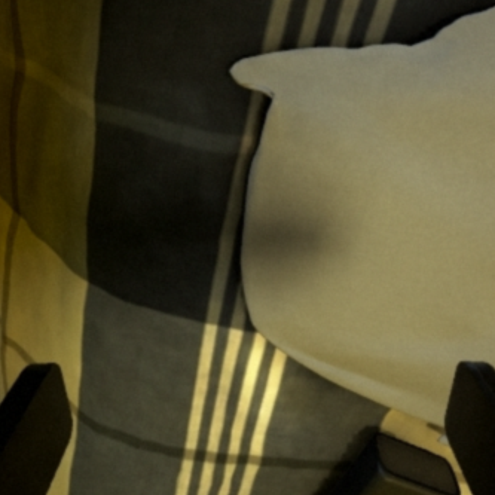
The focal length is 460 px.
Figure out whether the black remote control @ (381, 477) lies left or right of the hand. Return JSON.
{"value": "right"}
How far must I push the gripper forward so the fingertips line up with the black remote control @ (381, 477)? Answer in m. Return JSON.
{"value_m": 0.051}
